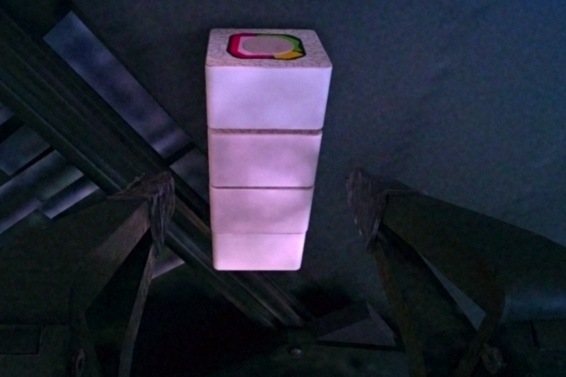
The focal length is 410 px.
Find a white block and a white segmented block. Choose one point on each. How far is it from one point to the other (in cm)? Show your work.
White block: pixel (289, 67), depth ≈ 12.0 cm
White segmented block: pixel (237, 216), depth ≈ 15.4 cm
Difference in the image plane ≈ 4.9 cm
Depth difference = 15.4 − 12.0 = 3.4 cm
Distance = √(difference in the image plane² + depth difference²) = √(4.9² + 3.4²) = 6.0 cm
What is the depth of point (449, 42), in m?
0.153
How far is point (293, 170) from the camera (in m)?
0.142
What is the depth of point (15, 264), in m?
0.078
